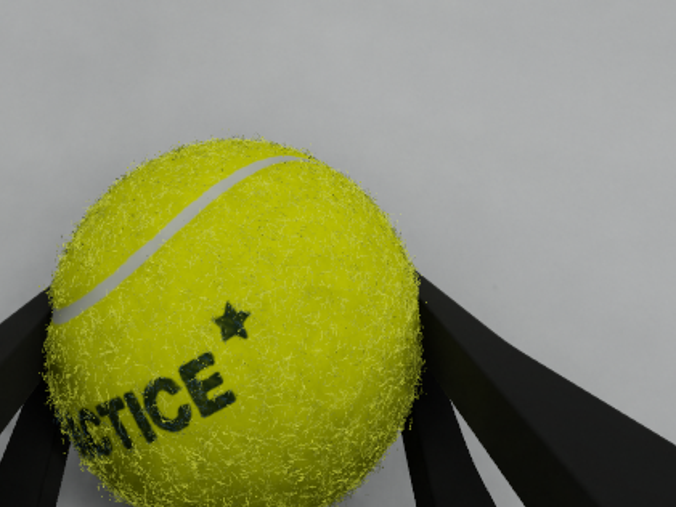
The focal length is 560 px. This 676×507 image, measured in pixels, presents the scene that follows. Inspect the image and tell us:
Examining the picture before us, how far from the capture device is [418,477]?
10.4 centimetres

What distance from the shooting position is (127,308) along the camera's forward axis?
73 mm

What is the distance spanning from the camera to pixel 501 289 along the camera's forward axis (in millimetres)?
160

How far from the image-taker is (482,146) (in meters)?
0.17

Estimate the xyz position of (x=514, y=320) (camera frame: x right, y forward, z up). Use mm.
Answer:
(43, 158, -15)

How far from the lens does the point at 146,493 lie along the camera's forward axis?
0.08 m

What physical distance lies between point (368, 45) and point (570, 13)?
0.236 ft

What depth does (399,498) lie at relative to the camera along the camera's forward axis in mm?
142

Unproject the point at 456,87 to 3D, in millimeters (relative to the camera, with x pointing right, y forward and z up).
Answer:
(36, 176, 54)

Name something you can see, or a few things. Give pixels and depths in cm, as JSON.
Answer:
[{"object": "yellow tennis ball", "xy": [305, 366], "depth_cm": 7.6}]

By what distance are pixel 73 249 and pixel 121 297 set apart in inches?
0.63

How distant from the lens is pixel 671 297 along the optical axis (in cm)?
16.7

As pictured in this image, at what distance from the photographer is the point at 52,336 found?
0.08 metres

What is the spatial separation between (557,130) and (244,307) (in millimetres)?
137
